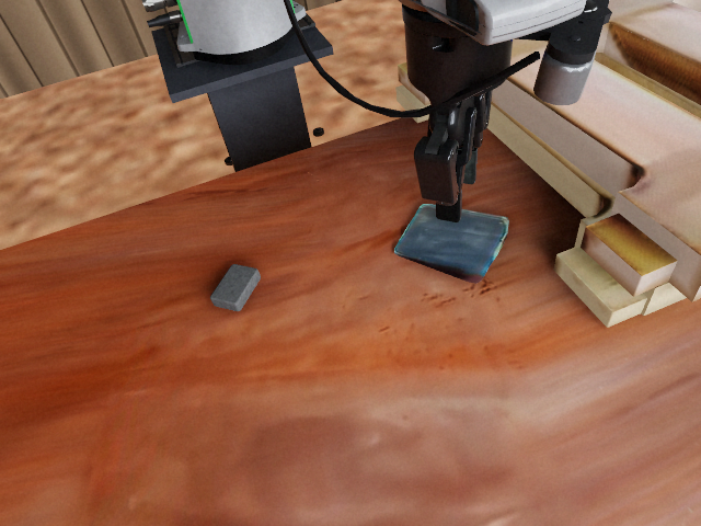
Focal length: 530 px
Operator: What's the depth of the blue-grey sandpaper sheet at pixel 466,254 in this frame? In meters, please.
Robot: 0.458
Operator: Is the surface at 558,266 or is the surface at 651,274 the farther one from the camera?
Robot: surface at 558,266
Operator: Give the depth of the grey sanding sponge at pixel 241,282 relative to the camera. In meters, please.
Robot: 0.462
